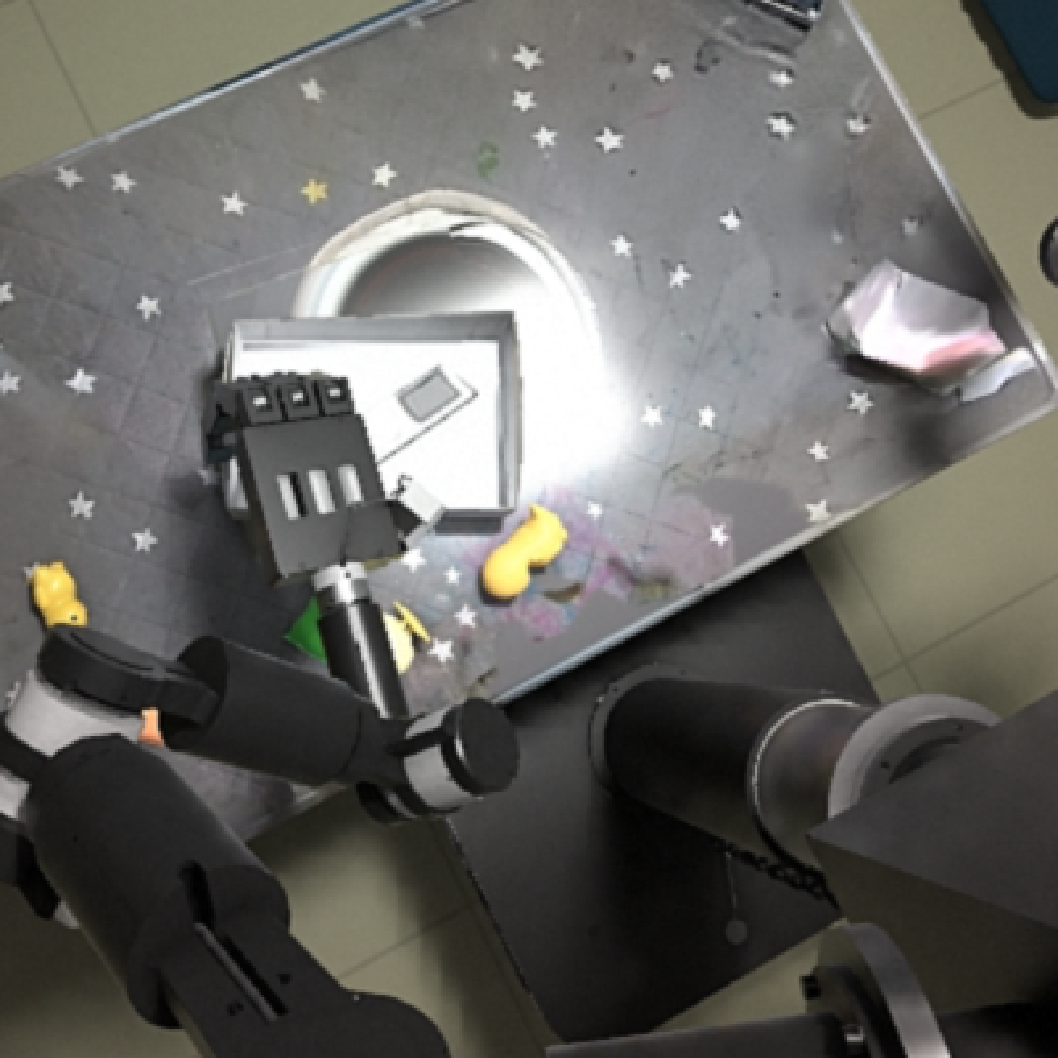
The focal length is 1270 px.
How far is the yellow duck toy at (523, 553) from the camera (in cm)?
124.5
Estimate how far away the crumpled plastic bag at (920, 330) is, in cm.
135.9
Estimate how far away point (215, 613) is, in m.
1.22
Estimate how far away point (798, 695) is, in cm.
110.1
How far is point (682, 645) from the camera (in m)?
1.62
